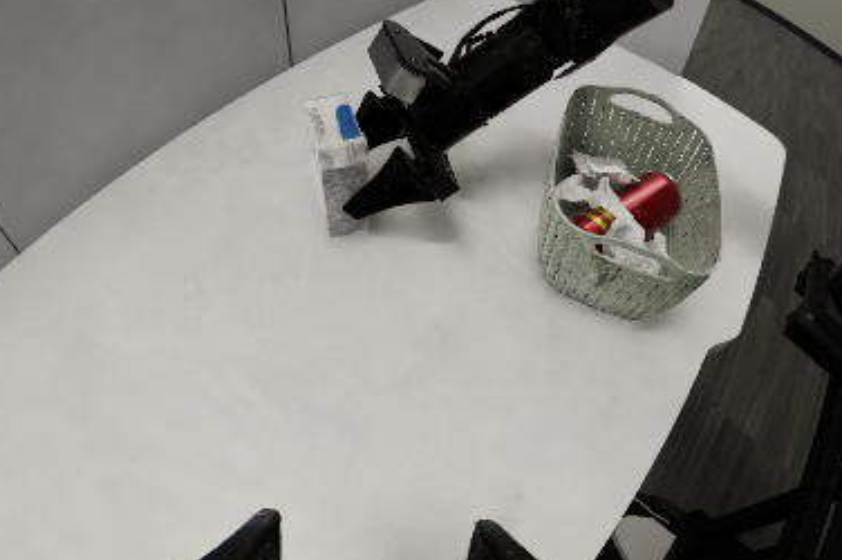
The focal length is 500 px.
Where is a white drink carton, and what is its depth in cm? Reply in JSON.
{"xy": [334, 164], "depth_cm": 37.2}
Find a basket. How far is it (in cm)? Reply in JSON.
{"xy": [612, 292], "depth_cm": 36.2}
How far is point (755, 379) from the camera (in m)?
1.11
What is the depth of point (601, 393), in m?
0.36
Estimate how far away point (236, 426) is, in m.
0.35
